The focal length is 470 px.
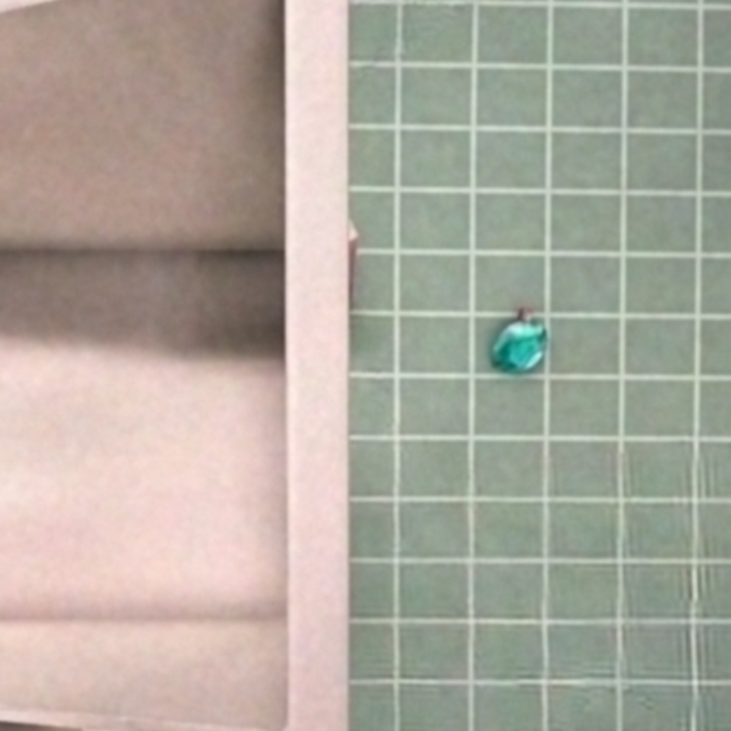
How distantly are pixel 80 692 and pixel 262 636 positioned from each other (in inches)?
1.32

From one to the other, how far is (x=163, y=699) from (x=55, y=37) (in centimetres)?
8.2

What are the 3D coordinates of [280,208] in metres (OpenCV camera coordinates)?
(-0.018, -0.024, 0.102)

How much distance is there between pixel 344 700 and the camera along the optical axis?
3.8cm

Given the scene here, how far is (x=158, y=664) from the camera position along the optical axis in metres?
0.06

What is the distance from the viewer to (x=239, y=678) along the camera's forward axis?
0.05 m

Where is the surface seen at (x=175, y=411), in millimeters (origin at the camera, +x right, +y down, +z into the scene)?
(-43, 14, 101)

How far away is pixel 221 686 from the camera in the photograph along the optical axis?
5.0 cm

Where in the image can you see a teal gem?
[531,337]

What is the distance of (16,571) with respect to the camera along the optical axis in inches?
3.39

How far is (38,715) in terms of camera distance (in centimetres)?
4.1

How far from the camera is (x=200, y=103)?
0.261ft

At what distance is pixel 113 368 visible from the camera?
103mm

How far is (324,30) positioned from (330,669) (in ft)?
0.21
